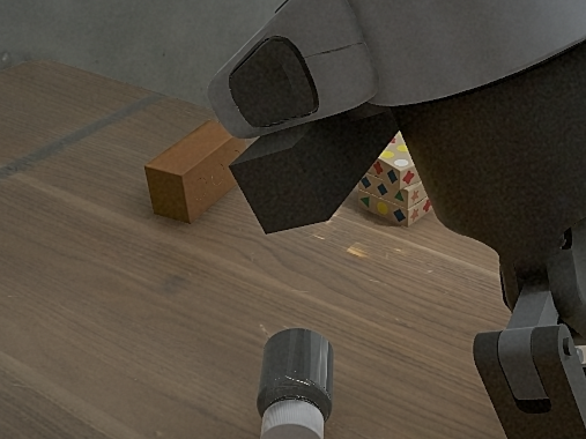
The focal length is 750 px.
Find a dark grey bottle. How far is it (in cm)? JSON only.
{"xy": [291, 371], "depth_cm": 45.1}
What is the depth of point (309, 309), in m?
0.571
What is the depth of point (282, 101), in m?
0.224
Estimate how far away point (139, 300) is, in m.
0.581
